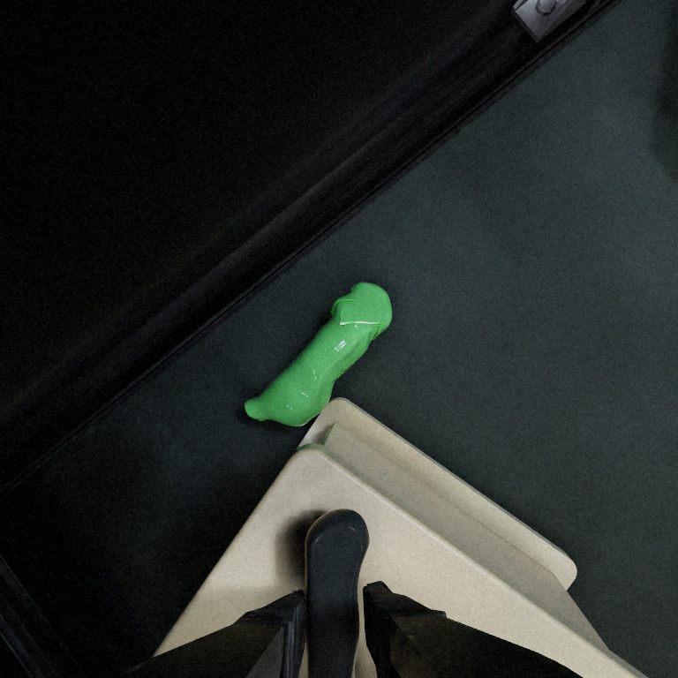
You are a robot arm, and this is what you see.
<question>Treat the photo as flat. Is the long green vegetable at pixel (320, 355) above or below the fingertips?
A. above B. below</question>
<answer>A.</answer>
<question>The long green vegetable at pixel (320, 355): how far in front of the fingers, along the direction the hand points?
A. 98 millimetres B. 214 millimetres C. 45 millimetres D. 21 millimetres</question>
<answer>A.</answer>
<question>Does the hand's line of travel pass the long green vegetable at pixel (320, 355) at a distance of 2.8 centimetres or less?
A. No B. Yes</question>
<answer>A.</answer>
